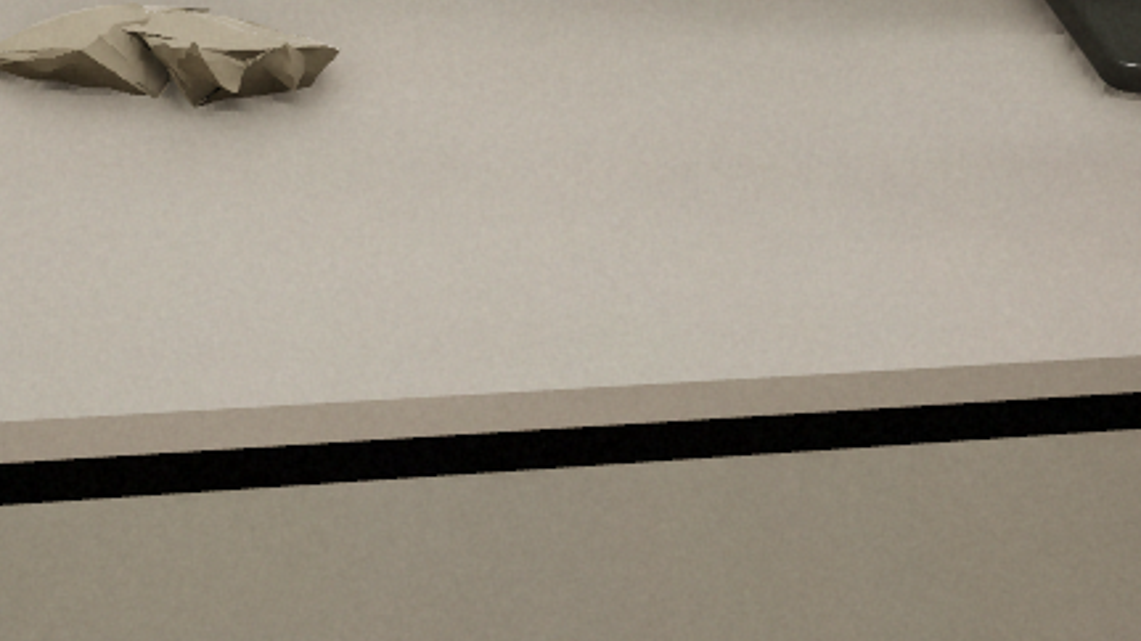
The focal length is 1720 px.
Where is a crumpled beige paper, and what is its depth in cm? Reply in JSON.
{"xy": [93, 59], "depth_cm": 33.9}
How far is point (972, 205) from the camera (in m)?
0.346
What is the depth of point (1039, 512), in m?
0.282
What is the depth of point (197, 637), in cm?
24.7
